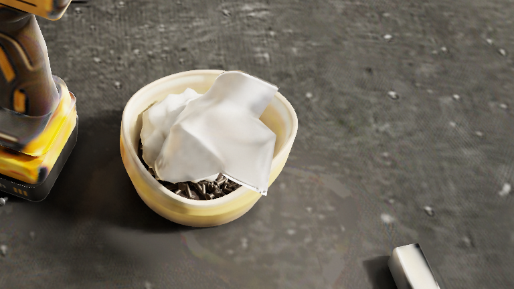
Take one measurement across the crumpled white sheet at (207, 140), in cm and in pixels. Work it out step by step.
Actual size ≈ 6.3 cm
Opposite edges: (202, 179), (215, 79)
Size in pixels = √((215 − 202)² + (179 − 79)²) = 101 px
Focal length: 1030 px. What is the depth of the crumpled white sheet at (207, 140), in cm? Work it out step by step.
Depth = focal length × actual size ÷ size in pixels = 1030 × 6.3 ÷ 101 = 64.2 cm
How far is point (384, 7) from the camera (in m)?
0.855
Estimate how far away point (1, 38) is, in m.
0.596
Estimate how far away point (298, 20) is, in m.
0.831
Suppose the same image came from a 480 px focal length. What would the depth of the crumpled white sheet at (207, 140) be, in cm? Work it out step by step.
Depth = focal length × actual size ÷ size in pixels = 480 × 6.3 ÷ 101 = 29.9 cm
